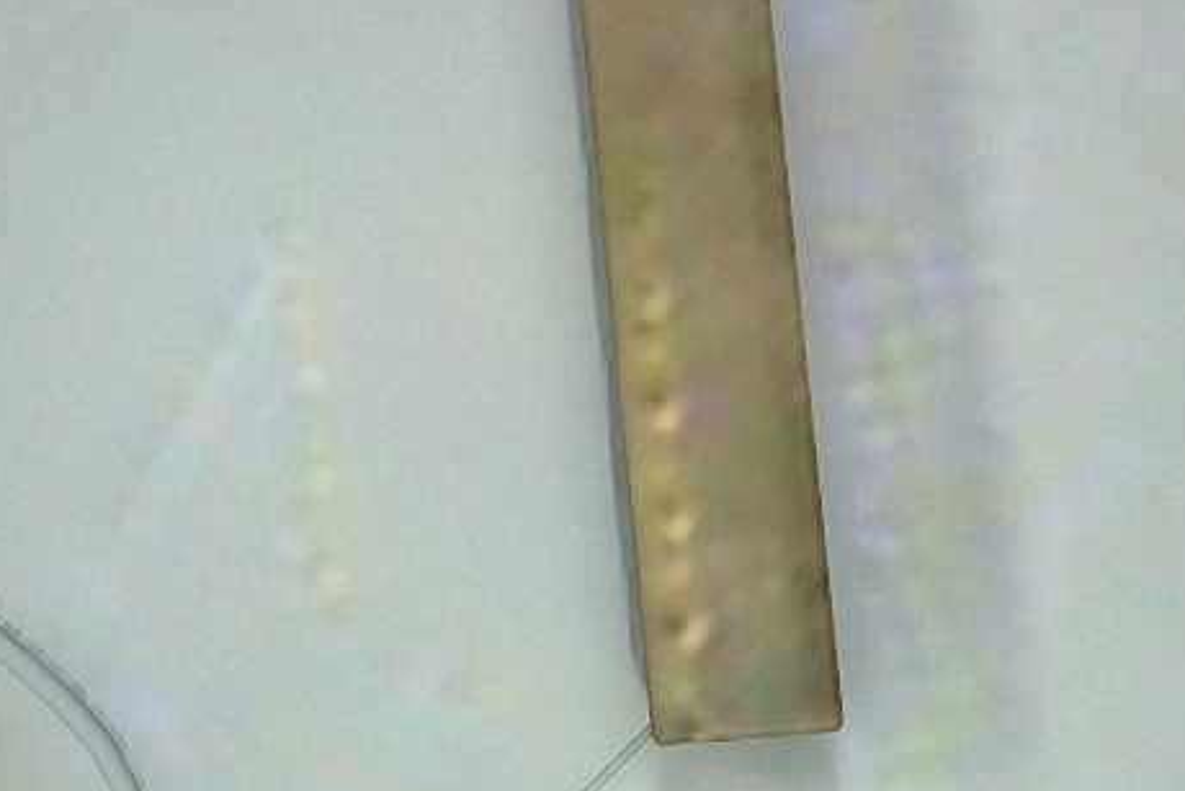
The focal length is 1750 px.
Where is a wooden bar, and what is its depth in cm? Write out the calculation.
Position in the image: (738, 637)
Endpoints: (611, 308), (800, 289)
Apparent size = sqrt((800 - 611)**2 + (308 - 289)**2) = 190 px
Physical size ~ 3.0 cm
Depth = focal length * physical size / apparent size = 1750 * 3.0 / 190 = 27.6 cm
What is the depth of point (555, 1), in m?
0.30
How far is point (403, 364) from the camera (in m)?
0.31
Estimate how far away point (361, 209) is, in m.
0.31
